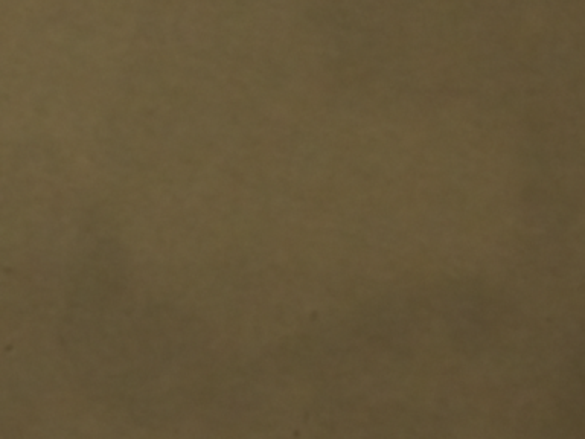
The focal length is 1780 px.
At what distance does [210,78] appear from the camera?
200 mm

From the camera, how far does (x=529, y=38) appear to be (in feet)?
0.661

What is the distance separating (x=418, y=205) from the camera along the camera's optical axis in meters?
0.200

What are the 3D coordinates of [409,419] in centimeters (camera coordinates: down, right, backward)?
(2.2, 1.3, -19.7)

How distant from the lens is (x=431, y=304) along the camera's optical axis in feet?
0.652

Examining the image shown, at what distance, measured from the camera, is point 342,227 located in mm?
199

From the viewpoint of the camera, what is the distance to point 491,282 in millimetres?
199

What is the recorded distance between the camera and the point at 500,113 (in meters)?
0.201

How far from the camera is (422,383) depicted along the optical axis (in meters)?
0.198

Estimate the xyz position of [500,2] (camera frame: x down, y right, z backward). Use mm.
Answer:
(-24, 23, -202)

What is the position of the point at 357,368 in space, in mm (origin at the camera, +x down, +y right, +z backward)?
(16, 7, -198)

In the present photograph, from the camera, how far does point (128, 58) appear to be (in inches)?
7.87
